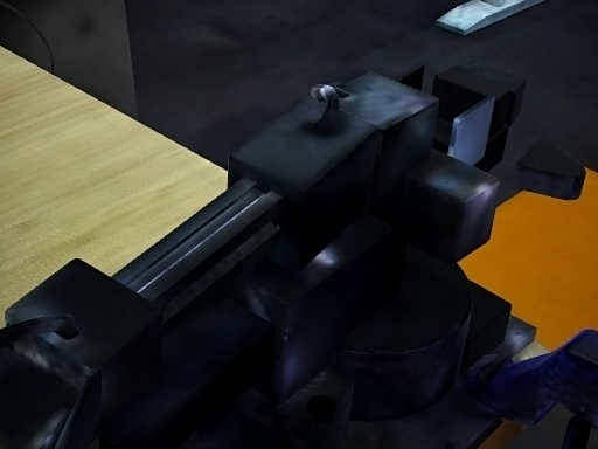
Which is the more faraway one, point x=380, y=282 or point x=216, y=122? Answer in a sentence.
In terms of distance to the camera, between point x=380, y=282 and point x=216, y=122 the larger belongs to point x=216, y=122.
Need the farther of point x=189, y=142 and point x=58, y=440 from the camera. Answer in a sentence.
Between point x=189, y=142 and point x=58, y=440, the one lying at greater depth is point x=189, y=142.
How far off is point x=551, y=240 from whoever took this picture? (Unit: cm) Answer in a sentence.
Along the camera's viewing axis, point x=551, y=240 is 211.7 cm out.
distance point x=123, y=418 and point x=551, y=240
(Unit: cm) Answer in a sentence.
The distance from point x=123, y=418 to point x=551, y=240 is 179.9 cm.
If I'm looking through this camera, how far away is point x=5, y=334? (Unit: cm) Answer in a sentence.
As far as I can tell, point x=5, y=334 is 34.8 cm from the camera.
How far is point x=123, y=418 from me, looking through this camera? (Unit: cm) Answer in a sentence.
As far as I can tell, point x=123, y=418 is 39.8 cm from the camera.
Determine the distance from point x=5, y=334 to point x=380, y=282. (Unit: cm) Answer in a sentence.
The distance of point x=5, y=334 from point x=380, y=282 is about 19.8 cm.
